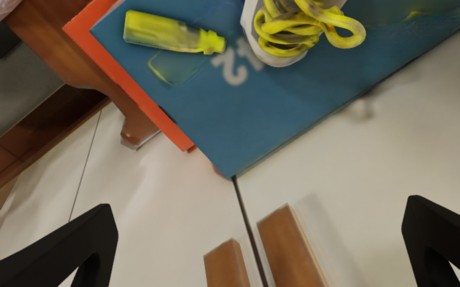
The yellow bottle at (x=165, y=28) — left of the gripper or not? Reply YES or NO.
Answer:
YES
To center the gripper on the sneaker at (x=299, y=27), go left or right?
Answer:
Right
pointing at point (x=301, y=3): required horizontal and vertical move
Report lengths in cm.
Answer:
3.1 cm to the right, 3.5 cm up
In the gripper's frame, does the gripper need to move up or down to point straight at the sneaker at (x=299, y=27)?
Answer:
Up
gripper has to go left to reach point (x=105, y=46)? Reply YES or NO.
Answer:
YES
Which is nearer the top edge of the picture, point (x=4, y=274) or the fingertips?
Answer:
The fingertips
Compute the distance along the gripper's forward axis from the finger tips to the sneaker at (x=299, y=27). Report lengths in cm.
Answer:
Approx. 19.2 cm
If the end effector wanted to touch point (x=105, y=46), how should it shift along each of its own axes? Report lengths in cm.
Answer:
12.8 cm to the left, 1.8 cm down, 23.8 cm forward
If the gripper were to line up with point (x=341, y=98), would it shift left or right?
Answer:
Right
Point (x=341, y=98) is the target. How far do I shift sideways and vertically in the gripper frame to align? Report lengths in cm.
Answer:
10.3 cm to the right, 8.6 cm down
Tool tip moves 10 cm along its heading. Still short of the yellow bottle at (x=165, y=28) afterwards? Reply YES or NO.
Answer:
YES
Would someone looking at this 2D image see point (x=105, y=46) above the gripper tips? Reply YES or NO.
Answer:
YES
